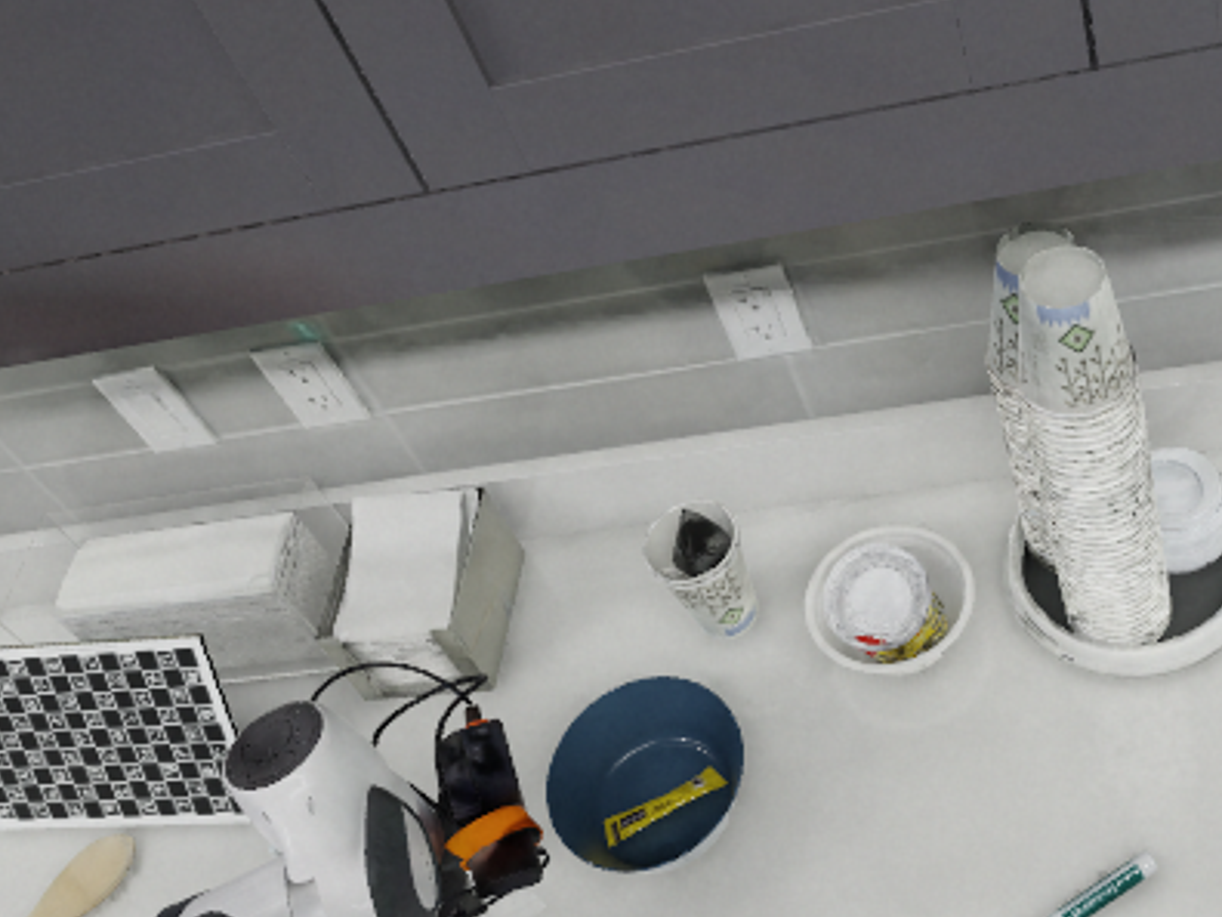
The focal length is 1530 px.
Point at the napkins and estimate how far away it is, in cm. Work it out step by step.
Pixel: (393, 588)
Edge pixels: (402, 638), (415, 494)
Span in pixels = √((415 − 402)² + (638 − 494)²) = 145 px
True span ≈ 14.5 cm
Distance = focal length × true span / span in pixels = 1530 × 14.5 / 145 = 153.0 cm
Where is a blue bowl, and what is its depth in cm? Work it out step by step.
Pixel: (640, 767)
Edge pixels: (644, 679), (644, 873)
Span in pixels = 873 − 679 = 194 px
True span ≈ 16.2 cm
Distance = focal length × true span / span in pixels = 1530 × 16.2 / 194 = 127.8 cm
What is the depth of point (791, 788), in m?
1.328
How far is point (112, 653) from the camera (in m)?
1.406
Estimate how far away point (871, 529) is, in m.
1.426
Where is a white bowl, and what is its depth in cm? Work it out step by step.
Pixel: (908, 538)
Edge pixels: (805, 600), (975, 600)
Span in pixels = 975 − 805 = 170 px
True span ≈ 15.4 cm
Distance = focal length × true span / span in pixels = 1530 × 15.4 / 170 = 138.6 cm
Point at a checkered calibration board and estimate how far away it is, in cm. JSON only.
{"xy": [10, 717], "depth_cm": 146.3}
